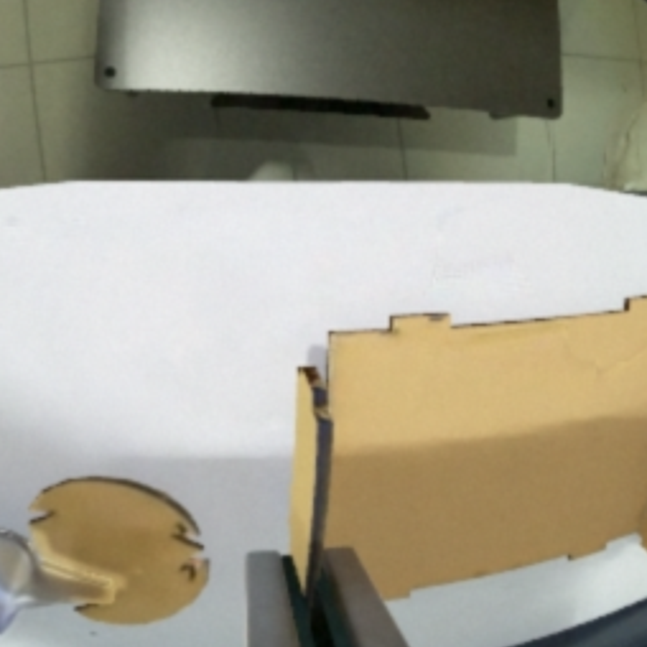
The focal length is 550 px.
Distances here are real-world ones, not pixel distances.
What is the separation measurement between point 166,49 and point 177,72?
0.029 meters

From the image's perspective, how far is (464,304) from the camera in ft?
0.445

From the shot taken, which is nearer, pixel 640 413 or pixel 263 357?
pixel 263 357

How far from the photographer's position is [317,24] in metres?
0.538

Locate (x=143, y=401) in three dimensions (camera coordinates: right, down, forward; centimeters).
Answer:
(-4.2, 2.0, 12.7)

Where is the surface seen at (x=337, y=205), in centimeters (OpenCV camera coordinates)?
(0.3, -2.7, 12.3)

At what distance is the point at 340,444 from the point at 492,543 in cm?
6.5

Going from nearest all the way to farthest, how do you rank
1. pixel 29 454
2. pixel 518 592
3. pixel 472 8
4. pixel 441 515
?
pixel 29 454 → pixel 441 515 → pixel 518 592 → pixel 472 8

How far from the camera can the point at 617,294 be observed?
14.5 centimetres

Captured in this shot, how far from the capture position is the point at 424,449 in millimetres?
142

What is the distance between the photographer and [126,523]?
134mm

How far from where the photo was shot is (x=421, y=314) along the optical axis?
0.133 meters

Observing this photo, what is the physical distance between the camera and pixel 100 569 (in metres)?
0.137

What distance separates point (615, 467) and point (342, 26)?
0.540 meters

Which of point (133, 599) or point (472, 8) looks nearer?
point (133, 599)

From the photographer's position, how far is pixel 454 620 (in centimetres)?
16.9

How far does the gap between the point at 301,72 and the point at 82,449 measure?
522mm
